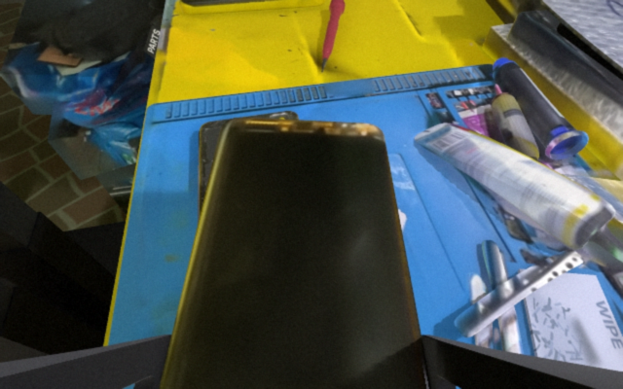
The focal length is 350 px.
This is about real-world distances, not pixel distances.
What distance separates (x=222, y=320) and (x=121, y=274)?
0.118 m

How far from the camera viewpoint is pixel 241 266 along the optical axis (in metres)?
0.126

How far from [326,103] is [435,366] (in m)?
0.228

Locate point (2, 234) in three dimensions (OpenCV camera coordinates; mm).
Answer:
(-317, 41, 358)

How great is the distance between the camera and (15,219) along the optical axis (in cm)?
37.1

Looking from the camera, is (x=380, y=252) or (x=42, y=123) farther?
(x=42, y=123)

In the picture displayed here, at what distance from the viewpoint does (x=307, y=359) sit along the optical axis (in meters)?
0.108

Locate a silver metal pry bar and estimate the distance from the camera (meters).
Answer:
[506,329], 0.174 meters

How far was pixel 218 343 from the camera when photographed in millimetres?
110

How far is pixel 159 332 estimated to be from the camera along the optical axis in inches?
7.13

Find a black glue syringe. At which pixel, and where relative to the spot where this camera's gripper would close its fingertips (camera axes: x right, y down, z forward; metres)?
[559, 146], offset (0.177, -0.086, 0.127)

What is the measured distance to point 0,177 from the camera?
4.007ft

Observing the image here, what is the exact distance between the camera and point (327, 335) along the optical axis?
0.367 ft

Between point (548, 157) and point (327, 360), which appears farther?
point (548, 157)

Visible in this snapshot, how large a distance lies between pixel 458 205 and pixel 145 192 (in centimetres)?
20.8

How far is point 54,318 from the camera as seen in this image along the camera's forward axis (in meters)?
0.403

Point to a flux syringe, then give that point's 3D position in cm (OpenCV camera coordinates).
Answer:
[506, 120], at (14.2, -5.4, 25.3)

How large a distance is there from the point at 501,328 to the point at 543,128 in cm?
14.9

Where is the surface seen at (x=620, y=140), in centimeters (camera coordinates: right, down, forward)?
(20.8, -3.6, 23.4)

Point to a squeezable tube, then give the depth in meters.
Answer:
(555,191), 0.200 meters

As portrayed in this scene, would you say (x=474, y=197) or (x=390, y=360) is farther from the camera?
(x=474, y=197)

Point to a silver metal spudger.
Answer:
(521,284)
